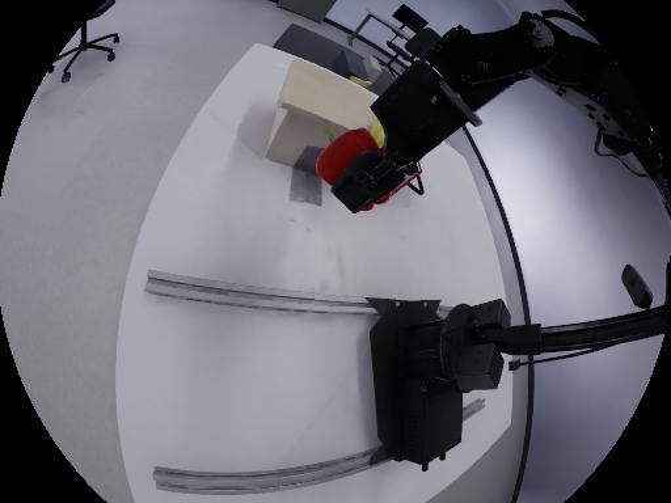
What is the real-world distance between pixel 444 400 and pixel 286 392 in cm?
19.6

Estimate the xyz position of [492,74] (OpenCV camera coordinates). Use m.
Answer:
(0.080, -0.091, 0.076)

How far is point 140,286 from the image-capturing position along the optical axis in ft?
0.584

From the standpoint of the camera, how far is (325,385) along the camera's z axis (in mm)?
244

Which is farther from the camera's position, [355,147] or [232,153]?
[232,153]

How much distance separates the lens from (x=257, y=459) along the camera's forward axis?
171 millimetres

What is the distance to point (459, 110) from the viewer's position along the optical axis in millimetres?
101

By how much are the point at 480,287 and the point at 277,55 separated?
791 millimetres

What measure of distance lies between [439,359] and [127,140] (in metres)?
1.494

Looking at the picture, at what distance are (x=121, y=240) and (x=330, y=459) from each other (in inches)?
41.08

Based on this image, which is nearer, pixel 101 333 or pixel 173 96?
pixel 101 333

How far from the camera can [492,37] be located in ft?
0.206

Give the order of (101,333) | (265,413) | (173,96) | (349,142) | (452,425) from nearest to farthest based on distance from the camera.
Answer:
(349,142)
(265,413)
(452,425)
(101,333)
(173,96)

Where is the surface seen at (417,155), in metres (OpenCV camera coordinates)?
(0.053, -0.062, 0.136)

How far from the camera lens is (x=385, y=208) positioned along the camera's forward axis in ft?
1.343

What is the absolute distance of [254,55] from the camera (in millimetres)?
394

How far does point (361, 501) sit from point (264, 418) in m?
0.208

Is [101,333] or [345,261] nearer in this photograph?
[345,261]

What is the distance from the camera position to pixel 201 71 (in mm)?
1157

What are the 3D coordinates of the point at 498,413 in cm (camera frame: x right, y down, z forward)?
(44.1, 43.8, 41.5)

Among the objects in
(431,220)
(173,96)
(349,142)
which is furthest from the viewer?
(173,96)

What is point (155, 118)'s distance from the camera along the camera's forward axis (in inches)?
35.20

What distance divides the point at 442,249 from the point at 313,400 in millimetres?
389
